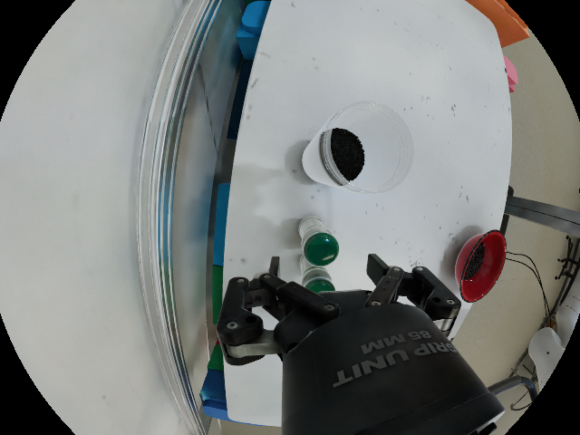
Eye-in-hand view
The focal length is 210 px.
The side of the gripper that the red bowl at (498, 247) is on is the right.
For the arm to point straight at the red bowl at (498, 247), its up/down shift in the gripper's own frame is 3.9 cm down.
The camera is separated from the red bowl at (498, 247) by 28.7 cm.
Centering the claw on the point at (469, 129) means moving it 32.1 cm right and 19.5 cm up.
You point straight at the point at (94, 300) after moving 37.2 cm left and 10.6 cm down.
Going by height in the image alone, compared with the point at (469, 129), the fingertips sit lower.
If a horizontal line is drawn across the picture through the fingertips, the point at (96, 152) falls above it.
